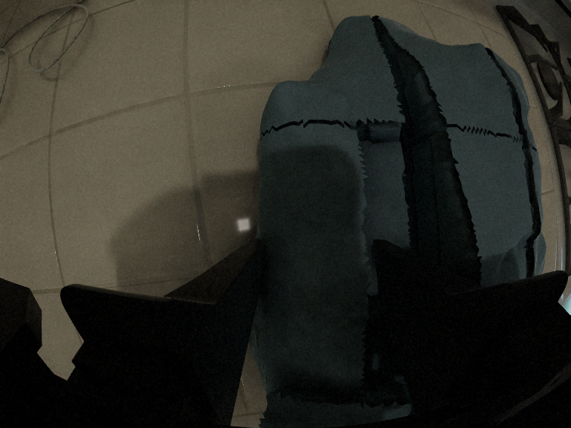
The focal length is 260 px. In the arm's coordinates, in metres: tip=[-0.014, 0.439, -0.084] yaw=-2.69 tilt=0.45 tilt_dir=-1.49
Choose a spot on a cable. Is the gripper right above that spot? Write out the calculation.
Cable: at (85, 8)
Where the gripper would land: (311, 247)
Gap right in the image ≈ -0.174 m
Gap up in the image ≈ 0.186 m
Image right, in the arm's axes = (cos(yaw), sin(yaw)) = (cos(-2.69), sin(-2.69)) = (-0.900, -0.436)
Image up, in the arm's axes = (-sin(yaw), cos(yaw)) = (0.436, -0.900)
Move = gap right × image right + gap up × image up = -0.174 × (-0.900, -0.436) + 0.186 × (0.436, -0.900) = (0.238, -0.092) m
New position = tip + move = (-0.014, 0.439) + (0.238, -0.092) = (0.224, 0.347) m
Length of the move = √(0.238² + (-0.092)²) = 0.255 m
Lined up (within 0.02 m)? 0.255 ≥ 0.02, so no
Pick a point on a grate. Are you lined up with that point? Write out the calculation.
Grate: at (552, 114)
Where the gripper would land: (311, 247)
Gap right in the image ≈ 0.398 m
Gap up in the image ≈ 0.166 m
Image right, in the arm's axes = (cos(yaw), sin(yaw)) = (cos(-2.69), sin(-2.69)) = (-0.900, -0.436)
Image up, in the arm's axes = (-sin(yaw), cos(yaw)) = (0.436, -0.900)
Move = gap right × image right + gap up × image up = 0.398 × (-0.900, -0.436) + 0.166 × (0.436, -0.900) = (-0.286, -0.323) m
New position = tip + move = (-0.014, 0.439) + (-0.286, -0.323) = (-0.300, 0.116) m
Length of the move = √((-0.286)² + (-0.323)²) = 0.431 m
Lined up (within 0.02 m)? 0.431 ≥ 0.02, so no
